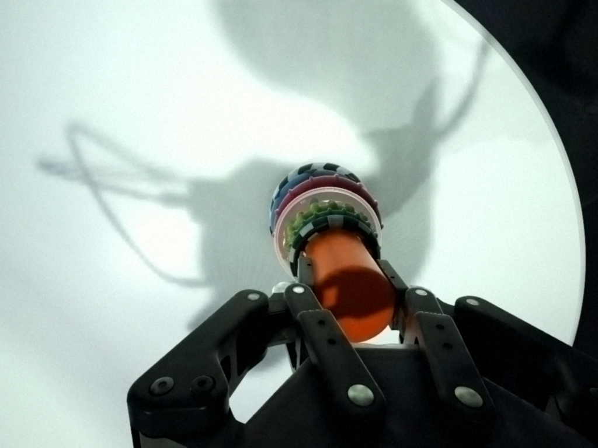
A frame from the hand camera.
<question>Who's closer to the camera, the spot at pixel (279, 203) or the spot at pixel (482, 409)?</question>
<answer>the spot at pixel (482, 409)</answer>
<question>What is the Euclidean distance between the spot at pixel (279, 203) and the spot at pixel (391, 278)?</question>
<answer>around 14.6 cm</answer>
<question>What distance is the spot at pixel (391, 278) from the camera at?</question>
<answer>around 14.1 cm</answer>
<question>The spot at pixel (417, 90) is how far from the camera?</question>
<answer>around 30.7 cm</answer>
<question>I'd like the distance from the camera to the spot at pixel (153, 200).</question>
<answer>around 33.0 cm</answer>
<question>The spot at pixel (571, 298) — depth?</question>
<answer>around 37.4 cm</answer>
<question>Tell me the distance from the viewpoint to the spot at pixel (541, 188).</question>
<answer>around 33.7 cm</answer>
